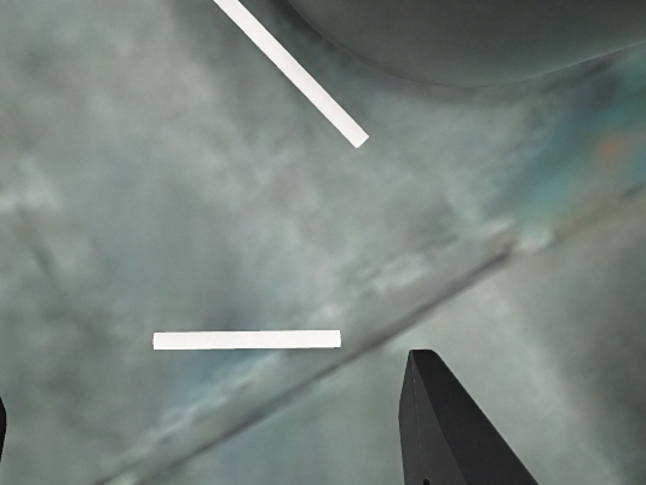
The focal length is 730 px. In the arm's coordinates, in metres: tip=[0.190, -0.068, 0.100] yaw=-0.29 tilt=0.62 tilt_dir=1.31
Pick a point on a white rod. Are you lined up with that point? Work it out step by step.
White rod: at (326, 340)
Where the gripper would land if it went straight down: (228, 298)
Offset right in the image ≈ 0.020 m
Offset up in the image ≈ -0.008 m
Image right, in the arm's axes = (cos(yaw), sin(yaw)) = (cos(-0.29), sin(-0.29)) = (0.958, -0.286)
Image up, in the arm's axes = (-sin(yaw), cos(yaw)) = (0.286, 0.958)
Move = offset right * image right + offset up * image up = 0.020 * (0.958, -0.286) + (-0.008) * (0.286, 0.958) = (0.017, -0.013) m
Goal = tip + move = (0.190, -0.068) + (0.017, -0.013) = (0.207, -0.081) m
Distance to move = sqrt(0.017^2 + (-0.013)^2) = 0.021 m
Lined up (within 0.02 m)? 0.021 >= 0.02, so no
